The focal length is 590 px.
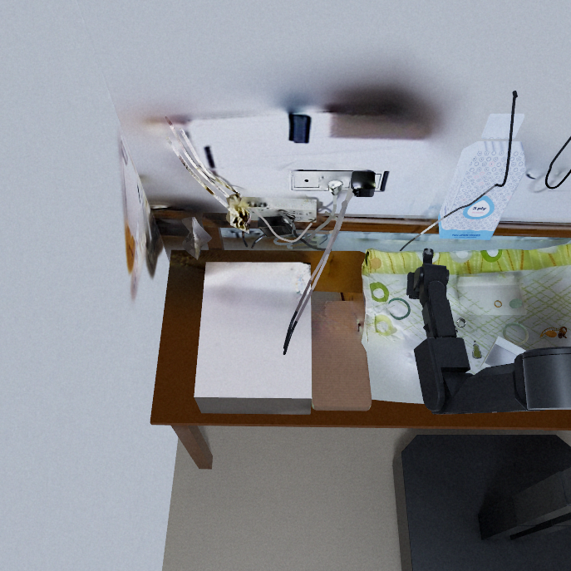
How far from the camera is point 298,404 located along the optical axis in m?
1.55

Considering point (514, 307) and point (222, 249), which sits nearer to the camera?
point (514, 307)

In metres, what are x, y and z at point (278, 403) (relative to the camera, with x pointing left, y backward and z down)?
(0.020, -1.550, 0.308)

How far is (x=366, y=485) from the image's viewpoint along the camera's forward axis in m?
2.25

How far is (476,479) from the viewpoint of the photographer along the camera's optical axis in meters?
2.02

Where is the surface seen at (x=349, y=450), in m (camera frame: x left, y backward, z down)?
(-0.248, -2.315, 0.643)

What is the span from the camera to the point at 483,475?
203.1 centimetres

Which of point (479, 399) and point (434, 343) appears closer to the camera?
point (479, 399)

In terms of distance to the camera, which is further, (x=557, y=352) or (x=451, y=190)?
(x=451, y=190)

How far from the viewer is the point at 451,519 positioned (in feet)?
6.45

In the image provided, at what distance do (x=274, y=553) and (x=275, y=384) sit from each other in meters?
0.94

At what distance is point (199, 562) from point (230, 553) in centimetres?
11.3

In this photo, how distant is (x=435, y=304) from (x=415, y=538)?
2.964 feet

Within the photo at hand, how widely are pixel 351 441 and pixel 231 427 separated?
1.569 feet

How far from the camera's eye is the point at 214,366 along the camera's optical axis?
1.55m

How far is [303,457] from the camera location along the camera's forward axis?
2.30 meters

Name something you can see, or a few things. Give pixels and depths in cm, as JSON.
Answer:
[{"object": "black power adapter", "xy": [363, 189], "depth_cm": 161.5}, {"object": "white power strip", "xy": [269, 206], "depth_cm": 171.1}]

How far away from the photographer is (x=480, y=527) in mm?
1939
